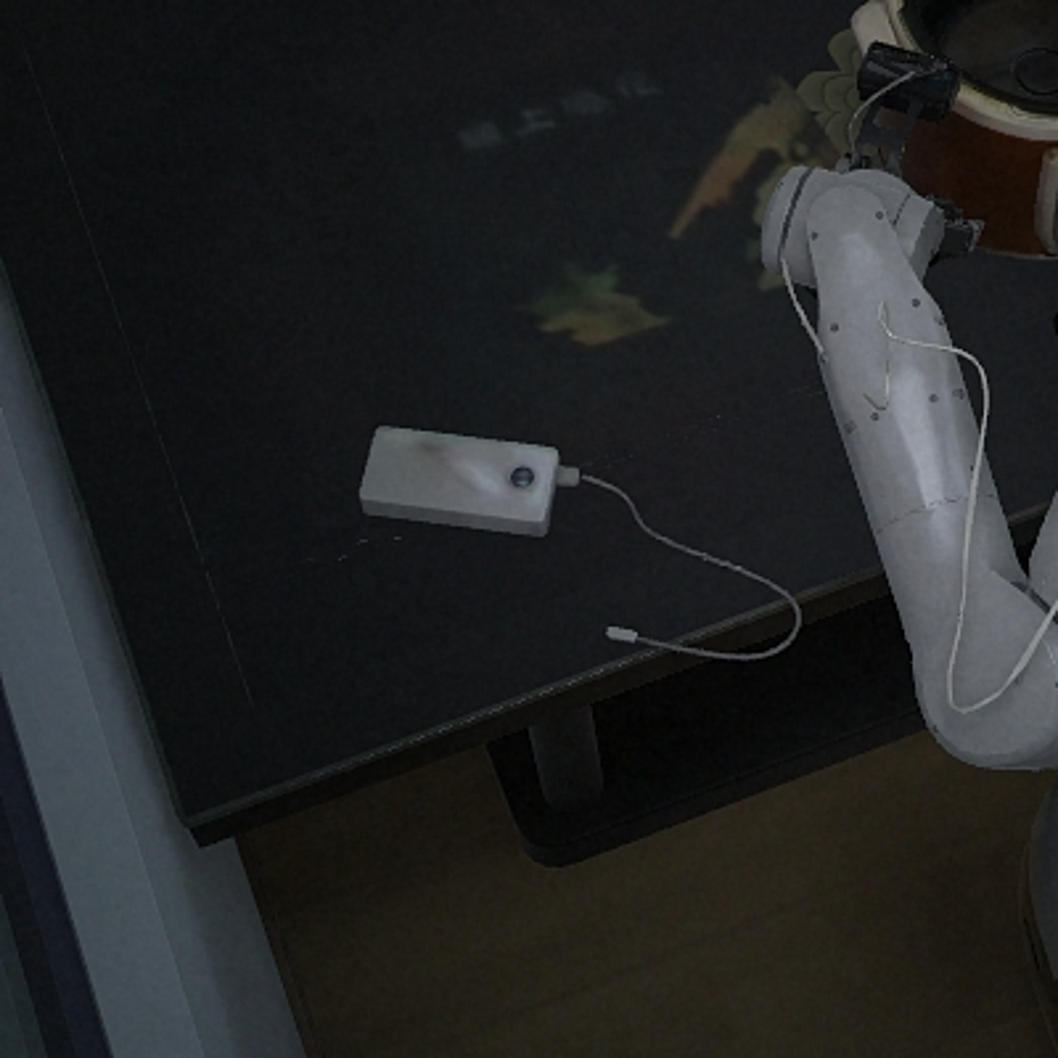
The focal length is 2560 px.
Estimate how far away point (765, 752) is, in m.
2.686
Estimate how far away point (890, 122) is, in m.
2.117
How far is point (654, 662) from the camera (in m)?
2.024
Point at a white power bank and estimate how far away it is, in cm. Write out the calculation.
Pixel: (503, 501)
Endpoints: (365, 468), (555, 493)
Size in the image = √((555 − 365)² + (493 − 468)²) = 192 px
Physical size ≈ 15.3 cm
Depth = focal length × physical size / size in the image = 2560 × 15.3 / 192 = 204.0 cm
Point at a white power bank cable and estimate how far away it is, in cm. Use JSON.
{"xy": [614, 630], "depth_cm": 199.9}
